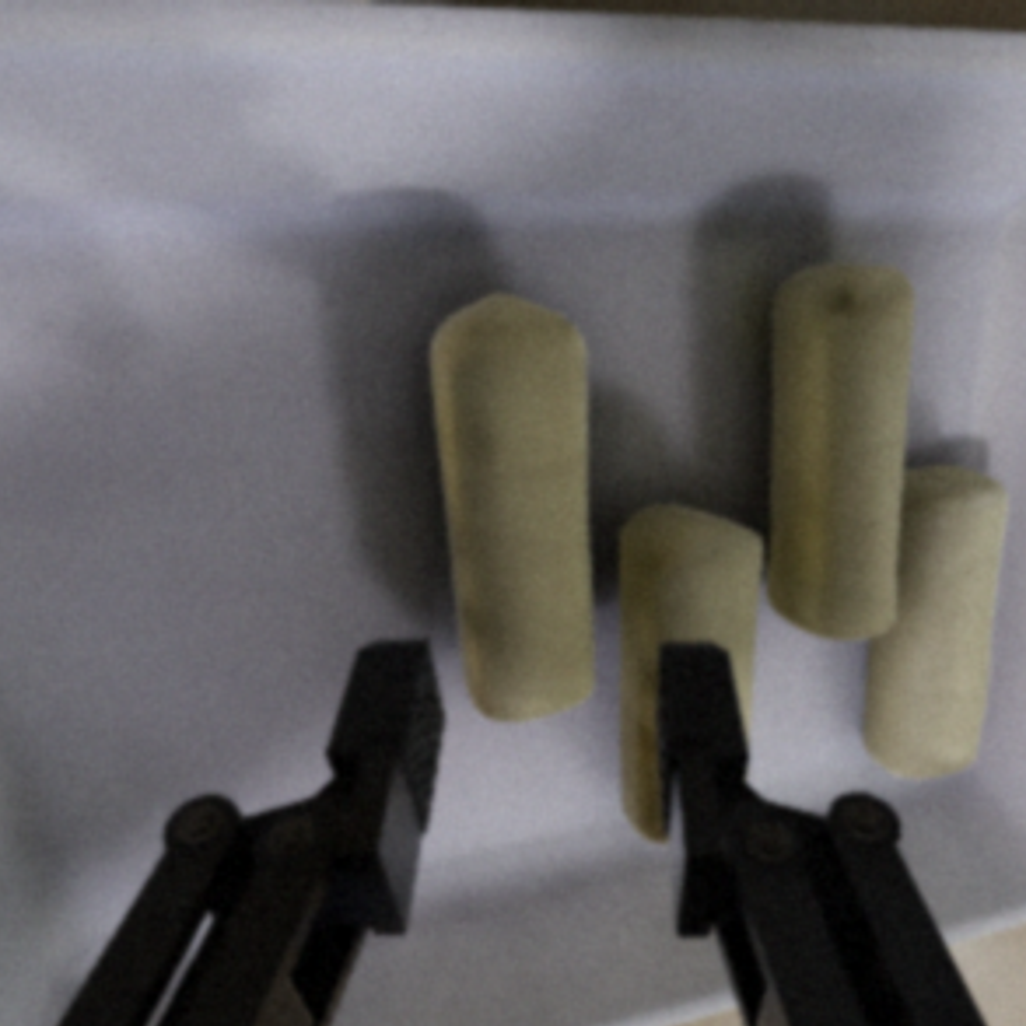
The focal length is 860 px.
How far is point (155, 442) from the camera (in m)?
0.135
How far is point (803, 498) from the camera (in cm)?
15.2
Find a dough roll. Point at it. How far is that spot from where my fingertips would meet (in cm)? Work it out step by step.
Where the fingertips would meet: at (547, 671), depth ≈ 11.5 cm
Dough roll: at (513, 442), depth ≈ 12.7 cm
Ahead = object depth - fingertip depth = 12.7 - 11.5 = 1.2 cm
Right of the fingertips ≈ -0.6 cm
Down from the fingertips ≈ -3.2 cm
Distance = √(ahead² + right² + down²) = √(1.2² + (-0.6)² + (-3.2)²) = 3.5 cm
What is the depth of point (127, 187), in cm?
11.7
